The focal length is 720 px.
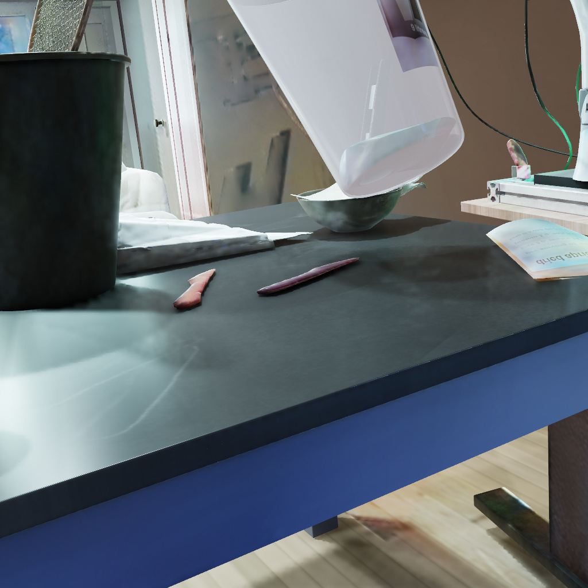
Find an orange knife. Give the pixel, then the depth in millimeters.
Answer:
(201, 281), 869 millimeters

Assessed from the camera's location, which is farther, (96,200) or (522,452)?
(522,452)

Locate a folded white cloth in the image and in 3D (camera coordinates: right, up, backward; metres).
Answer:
(157, 245), at (-0.185, 0.066, -0.984)

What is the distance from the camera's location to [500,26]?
2509 mm

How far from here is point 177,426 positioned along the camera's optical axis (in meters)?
0.485

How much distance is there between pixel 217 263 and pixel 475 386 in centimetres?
47.9

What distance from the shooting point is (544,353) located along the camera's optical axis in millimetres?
655

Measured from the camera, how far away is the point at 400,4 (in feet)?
2.737

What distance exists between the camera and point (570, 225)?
43.88 inches

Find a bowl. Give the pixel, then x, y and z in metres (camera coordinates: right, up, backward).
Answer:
(340, 221), at (0.070, 0.110, -1.099)

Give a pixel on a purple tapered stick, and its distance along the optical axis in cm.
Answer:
[311,275], 84.1 cm

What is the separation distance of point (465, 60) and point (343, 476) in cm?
242.0

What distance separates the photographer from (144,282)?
3.035 ft

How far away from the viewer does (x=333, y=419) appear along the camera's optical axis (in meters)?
0.519

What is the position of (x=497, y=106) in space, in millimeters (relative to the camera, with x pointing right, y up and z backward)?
(729, 671, -2595)

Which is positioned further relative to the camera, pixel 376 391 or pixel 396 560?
pixel 396 560

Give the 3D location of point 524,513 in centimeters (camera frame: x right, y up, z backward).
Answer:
(48.2, -45.9, -151.5)

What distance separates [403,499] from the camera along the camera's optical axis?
1777 millimetres

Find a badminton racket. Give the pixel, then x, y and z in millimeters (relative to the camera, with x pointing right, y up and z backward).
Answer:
(85, 18), at (-217, 287, -755)

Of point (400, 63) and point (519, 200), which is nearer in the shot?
point (400, 63)

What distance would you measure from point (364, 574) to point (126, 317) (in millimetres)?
983

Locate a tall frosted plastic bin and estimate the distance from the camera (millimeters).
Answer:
(343,92), 835 millimeters

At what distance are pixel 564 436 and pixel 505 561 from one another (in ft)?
1.267
